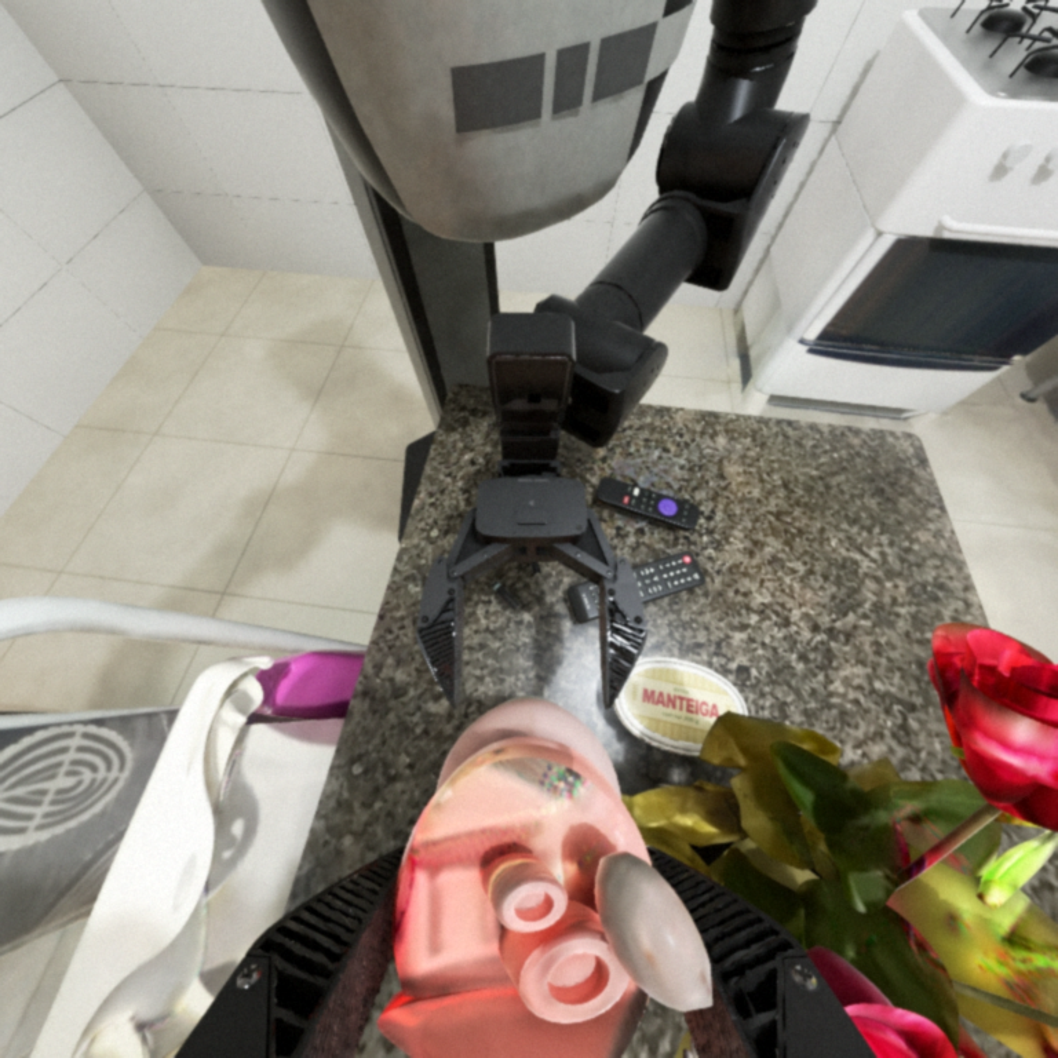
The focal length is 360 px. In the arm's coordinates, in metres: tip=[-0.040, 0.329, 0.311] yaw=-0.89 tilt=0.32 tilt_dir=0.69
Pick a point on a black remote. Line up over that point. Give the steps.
Black remote: pixel (674, 513)
Spot straight below the gripper: (528, 744)
Gap right in the picture ≈ 0.187 m
Gap up in the picture ≈ 0.261 m
Picture right, in the arm's axes = (cos(yaw), sin(yaw)) = (cos(-0.89), sin(-0.89)) = (0.629, -0.777)
Picture up, in the arm's axes = (-sin(yaw), cos(yaw)) = (0.777, 0.629)
Move = gap right × picture right + gap up × picture up = 0.187 × (0.629, -0.777) + 0.261 × (0.777, 0.629) = (0.320, 0.019) m
New position = tip + move = (-0.040, 0.329) + (0.320, 0.019) = (0.280, 0.348) m
Length of the move = √(0.320² + 0.019²) = 0.321 m
Lined up before moving (within 0.02 m)? 0.321 ≥ 0.02, so no
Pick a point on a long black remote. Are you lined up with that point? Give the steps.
Long black remote: pixel (653, 582)
Spot straight below the gripper: (528, 744)
Gap right in the picture ≈ 0.148 m
Gap up in the picture ≈ 0.170 m
Picture right, in the arm's axes = (cos(yaw), sin(yaw)) = (cos(-0.89), sin(-0.89)) = (0.629, -0.777)
Picture up, in the arm's axes = (-sin(yaw), cos(yaw)) = (0.777, 0.629)
Move = gap right × picture right + gap up × picture up = 0.148 × (0.629, -0.777) + 0.170 × (0.777, 0.629) = (0.225, -0.008) m
New position = tip + move = (-0.040, 0.329) + (0.225, -0.008) = (0.185, 0.321) m
Length of the move = √(0.225² + (-0.008)²) = 0.225 m
Lined up (within 0.02 m)? 0.225 ≥ 0.02, so no
